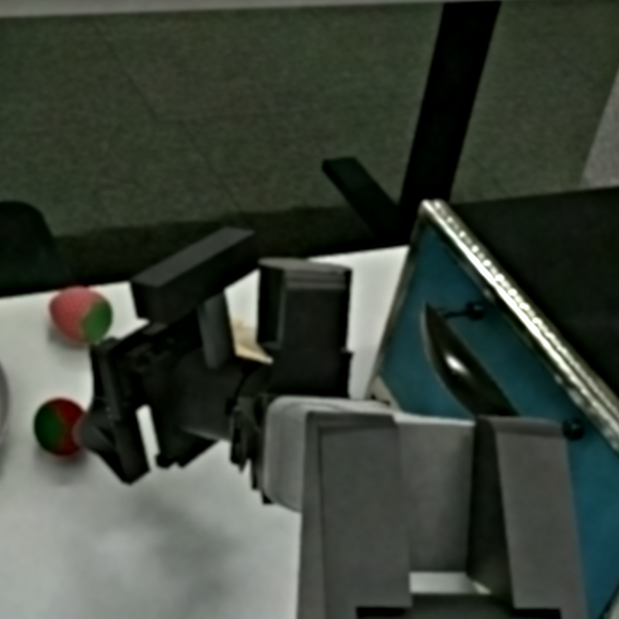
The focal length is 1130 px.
Prompt: How far is the pink strawberry at (82, 322) from me, looking through this camera? Use cm. Reply in plain English.
Response: Around 93.5 cm.

Prompt: How far is the spot at pixel (106, 431) from me, looking through this camera? Use cm. Reply in plain English.
Response: Around 75.8 cm.

Prompt: How far is the spot at pixel (178, 566) from me, looking through this camera? Use cm. Reply in plain English.
Response: Around 78.4 cm.

Prompt: How far is the spot at pixel (61, 95) from me, looking through this camera? Use cm. Reply in plain English.
Response: Around 255.5 cm.

